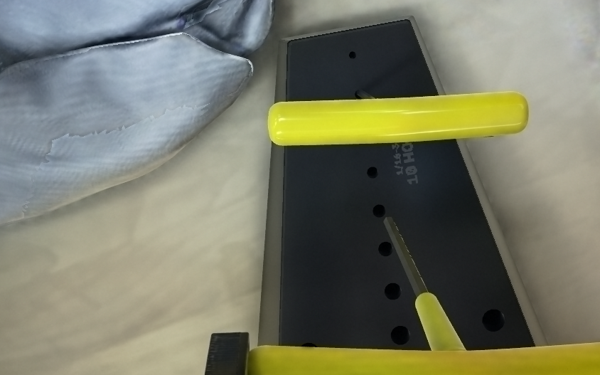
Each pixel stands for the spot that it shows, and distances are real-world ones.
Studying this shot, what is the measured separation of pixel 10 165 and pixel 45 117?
3.2cm

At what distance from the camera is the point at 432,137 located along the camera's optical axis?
26.0cm

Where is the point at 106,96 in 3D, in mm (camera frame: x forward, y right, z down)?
(331, -73, -34)

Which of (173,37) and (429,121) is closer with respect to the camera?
(429,121)

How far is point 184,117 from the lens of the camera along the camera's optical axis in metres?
0.343

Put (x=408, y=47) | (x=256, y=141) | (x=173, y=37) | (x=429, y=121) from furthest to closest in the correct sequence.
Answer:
(x=256, y=141)
(x=408, y=47)
(x=173, y=37)
(x=429, y=121)

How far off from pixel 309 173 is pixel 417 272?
5.85 inches

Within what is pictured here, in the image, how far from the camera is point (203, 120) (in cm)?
35.0

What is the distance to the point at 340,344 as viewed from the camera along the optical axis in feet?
1.183

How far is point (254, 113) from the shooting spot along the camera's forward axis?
0.371 meters

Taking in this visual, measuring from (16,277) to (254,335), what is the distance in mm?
109

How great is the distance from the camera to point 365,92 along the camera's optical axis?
0.339m

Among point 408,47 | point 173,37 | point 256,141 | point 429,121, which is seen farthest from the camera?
point 256,141

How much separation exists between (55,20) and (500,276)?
202 millimetres

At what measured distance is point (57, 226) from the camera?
1.255ft

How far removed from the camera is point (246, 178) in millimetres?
379

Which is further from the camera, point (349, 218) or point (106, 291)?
point (106, 291)

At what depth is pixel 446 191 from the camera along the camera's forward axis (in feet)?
1.161

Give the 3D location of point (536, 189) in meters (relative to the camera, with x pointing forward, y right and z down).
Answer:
(0.383, 0.104, 0.001)

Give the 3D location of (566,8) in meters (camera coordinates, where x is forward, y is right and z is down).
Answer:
(0.362, 0.111, -0.074)

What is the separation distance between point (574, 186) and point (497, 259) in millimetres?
57

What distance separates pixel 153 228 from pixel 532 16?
0.607 feet
